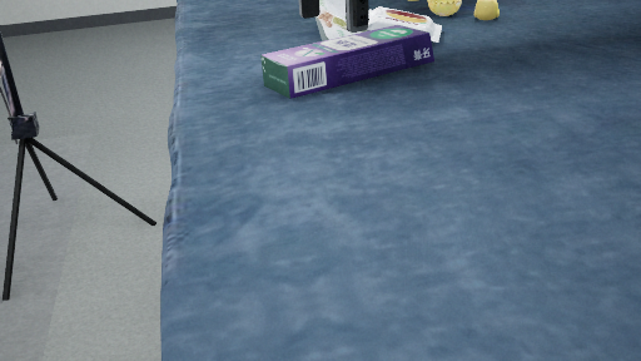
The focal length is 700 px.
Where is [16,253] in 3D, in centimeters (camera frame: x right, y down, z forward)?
(-87.1, 21.0, 201.2)

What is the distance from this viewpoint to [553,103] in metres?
0.634

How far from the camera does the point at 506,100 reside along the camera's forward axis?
2.130ft

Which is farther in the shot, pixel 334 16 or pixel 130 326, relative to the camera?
pixel 130 326

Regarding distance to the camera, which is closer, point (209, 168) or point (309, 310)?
point (309, 310)

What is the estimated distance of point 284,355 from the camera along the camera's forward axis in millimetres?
342

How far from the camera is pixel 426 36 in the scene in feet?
2.498

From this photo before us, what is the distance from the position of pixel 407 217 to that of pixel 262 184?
11.9 cm

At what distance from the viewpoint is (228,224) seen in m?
0.467

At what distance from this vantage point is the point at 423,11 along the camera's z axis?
3.336 ft

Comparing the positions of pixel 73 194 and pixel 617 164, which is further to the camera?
pixel 73 194

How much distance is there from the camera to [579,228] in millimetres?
431

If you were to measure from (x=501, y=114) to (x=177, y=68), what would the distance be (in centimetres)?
40.6

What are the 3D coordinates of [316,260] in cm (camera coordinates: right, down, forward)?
(-0.3, 4.8, 42.0)

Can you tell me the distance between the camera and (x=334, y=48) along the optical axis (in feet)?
2.392

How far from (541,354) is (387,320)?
0.077 metres

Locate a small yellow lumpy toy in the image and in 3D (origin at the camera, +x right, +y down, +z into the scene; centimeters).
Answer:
[485, 10], at (21.8, -22.5, 93.0)

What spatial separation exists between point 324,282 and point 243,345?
6.6cm
